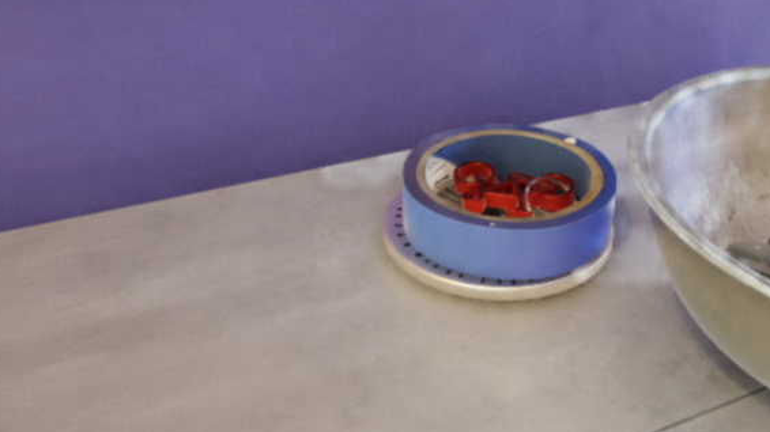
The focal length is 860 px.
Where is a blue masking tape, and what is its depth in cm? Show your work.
Pixel: (431, 162)
Edges: (403, 201), (614, 201)
Apparent span = 614 - 403 = 211 px
Actual span ≈ 8.8 cm
Distance = focal length × actual span / apparent span = 860 × 8.8 / 211 = 35.9 cm
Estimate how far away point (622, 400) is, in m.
0.305
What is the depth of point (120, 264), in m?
0.359
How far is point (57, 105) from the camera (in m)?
0.385
